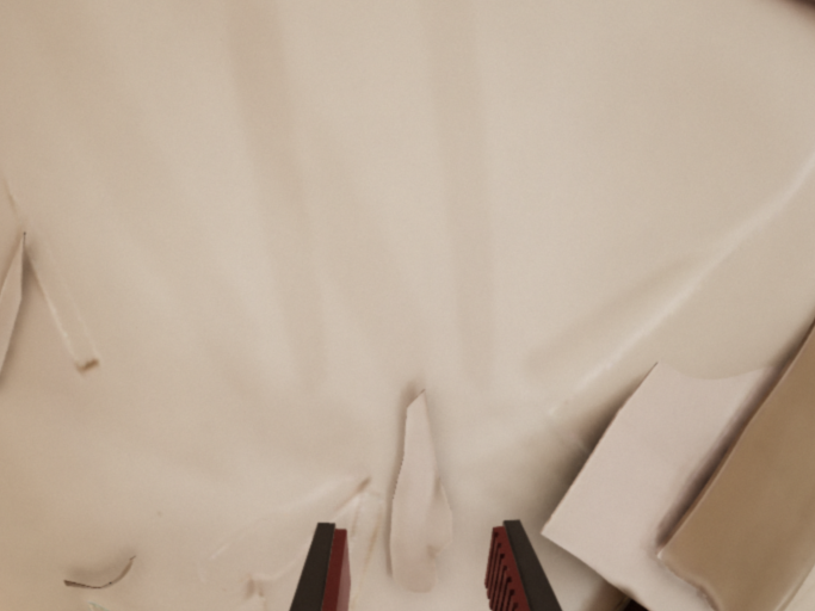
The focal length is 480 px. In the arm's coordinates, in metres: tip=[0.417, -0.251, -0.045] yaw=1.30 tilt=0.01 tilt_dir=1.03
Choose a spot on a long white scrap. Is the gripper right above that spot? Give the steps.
Long white scrap: at (408, 549)
Where the gripper would land: (414, 502)
Gap right in the picture ≈ -0.002 m
Gap up in the picture ≈ -0.020 m
Picture right, in the arm's axes = (cos(yaw), sin(yaw)) = (cos(1.30), sin(1.30)) = (0.267, 0.964)
Picture up, in the arm's axes = (-sin(yaw), cos(yaw)) = (-0.964, 0.267)
Move = gap right · picture right + gap up · picture up = -0.002 · (0.267, 0.964) + (-0.020) · (-0.964, 0.267) = (0.019, -0.007) m
Target = tip + move = (0.417, -0.251) + (0.019, -0.007) = (0.436, -0.258) m
Distance to move = √(0.019² + (-0.007)²) = 0.02025 m
Lined up (within 0.02 m)? 0.02025 ≥ 0.02, so no
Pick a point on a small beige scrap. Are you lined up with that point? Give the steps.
Small beige scrap: at (13, 282)
Where the gripper would land: (414, 502)
Gap right in the picture ≈ -0.128 m
Gap up in the picture ≈ 0.073 m
Picture right, in the arm's axes = (cos(yaw), sin(yaw)) = (cos(1.30), sin(1.30)) = (0.267, 0.964)
Picture up, in the arm's axes = (-sin(yaw), cos(yaw)) = (-0.964, 0.267)
Move = gap right · picture right + gap up · picture up = -0.128 · (0.267, 0.964) + 0.073 · (-0.964, 0.267) = (-0.105, -0.104) m
Target = tip + move = (0.417, -0.251) + (-0.105, -0.104) = (0.312, -0.355) m
Distance to move = √((-0.105)² + (-0.104)²) = 0.148 m
Lined up (within 0.02 m)? 0.148 ≥ 0.02, so no
